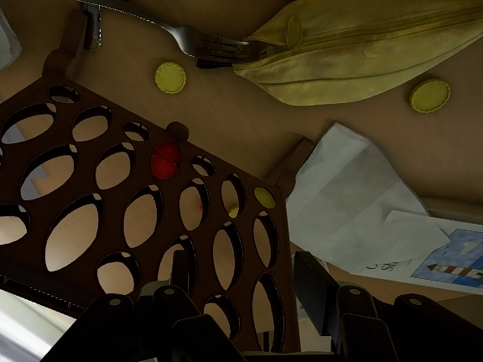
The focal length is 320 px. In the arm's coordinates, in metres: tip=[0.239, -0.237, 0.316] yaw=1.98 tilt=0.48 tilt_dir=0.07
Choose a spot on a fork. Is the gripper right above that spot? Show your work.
Fork: pixel (190, 38)
Spot straight below the gripper: (248, 97)
Gap right in the picture ≈ -0.058 m
Gap up in the picture ≈ 0.062 m
Picture right, in the arm's axes = (cos(yaw), sin(yaw)) = (cos(1.98), sin(1.98)) = (-0.398, 0.917)
Picture up, in the arm's axes = (-sin(yaw), cos(yaw)) = (-0.917, -0.398)
Move = gap right * picture right + gap up * picture up = -0.058 * (-0.398, 0.917) + 0.062 * (-0.917, -0.398) = (-0.034, -0.078) m
New position = tip + move = (0.239, -0.237) + (-0.034, -0.078) = (0.205, -0.315) m
Distance to move = sqrt((-0.034)^2 + (-0.078)^2) = 0.085 m
Lined up (within 0.02 m)? 0.085 >= 0.02, so no
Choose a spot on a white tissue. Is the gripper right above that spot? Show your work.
White tissue: pixel (340, 193)
Spot straight below the gripper: (248, 97)
Gap right in the picture ≈ 0.120 m
Gap up in the picture ≈ -0.105 m
Picture right, in the arm's axes = (cos(yaw), sin(yaw)) = (cos(1.98), sin(1.98)) = (-0.398, 0.917)
Picture up, in the arm's axes = (-sin(yaw), cos(yaw)) = (-0.917, -0.398)
Move = gap right * picture right + gap up * picture up = 0.120 * (-0.398, 0.917) + (-0.105) * (-0.917, -0.398) = (0.049, 0.152) m
New position = tip + move = (0.239, -0.237) + (0.049, 0.152) = (0.288, -0.085) m
Distance to move = sqrt(0.049^2 + 0.152^2) = 0.160 m
Lined up (within 0.02 m)? 0.160 >= 0.02, so no
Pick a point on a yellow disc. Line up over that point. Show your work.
Yellow disc: pixel (433, 92)
Spot straight below the gripper: (248, 97)
Gap right in the picture ≈ 0.169 m
Gap up in the picture ≈ 0.023 m
Picture right, in the arm's axes = (cos(yaw), sin(yaw)) = (cos(1.98), sin(1.98)) = (-0.398, 0.917)
Picture up, in the arm's axes = (-sin(yaw), cos(yaw)) = (-0.917, -0.398)
Move = gap right * picture right + gap up * picture up = 0.169 * (-0.398, 0.917) + 0.023 * (-0.917, -0.398) = (-0.088, 0.146) m
New position = tip + move = (0.239, -0.237) + (-0.088, 0.146) = (0.151, -0.091) m
Distance to move = sqrt((-0.088)^2 + 0.146^2) = 0.170 m
Already lined up (within 0.02 m)? 0.170 >= 0.02, so no
